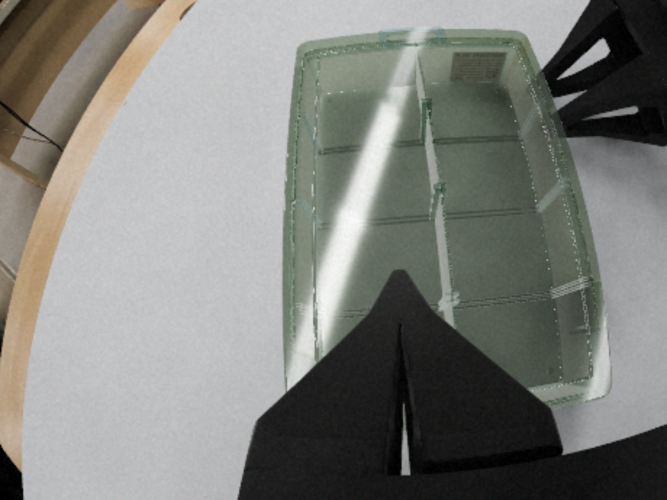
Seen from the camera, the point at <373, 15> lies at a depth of 0.237 meters.
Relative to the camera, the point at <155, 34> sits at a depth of 0.326 meters.
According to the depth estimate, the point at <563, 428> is 0.141 meters from the camera.
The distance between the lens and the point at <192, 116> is 0.241 meters.
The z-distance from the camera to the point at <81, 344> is 0.211 meters.
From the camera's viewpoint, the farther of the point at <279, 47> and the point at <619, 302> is the point at <279, 47>.
